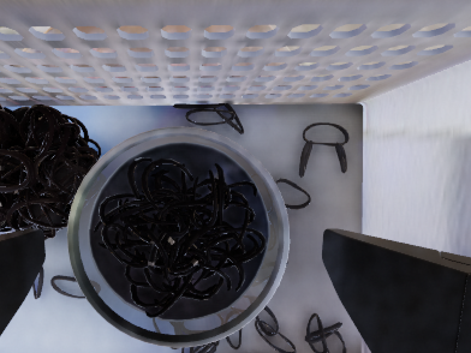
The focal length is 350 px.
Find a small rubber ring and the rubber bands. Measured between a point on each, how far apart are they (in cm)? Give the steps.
Small rubber ring: at (5, 190), depth ≈ 14.8 cm
Rubber bands: at (165, 261), depth ≈ 12.6 cm
Difference in the image plane ≈ 7.4 cm
Depth difference = 14.8 − 12.6 = 2.2 cm
Straight-line distance = √(difference in the image plane² + depth difference²) = √(7.4² + 2.2²) = 7.7 cm
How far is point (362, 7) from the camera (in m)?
0.08
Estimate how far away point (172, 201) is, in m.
0.13
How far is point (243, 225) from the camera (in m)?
0.13
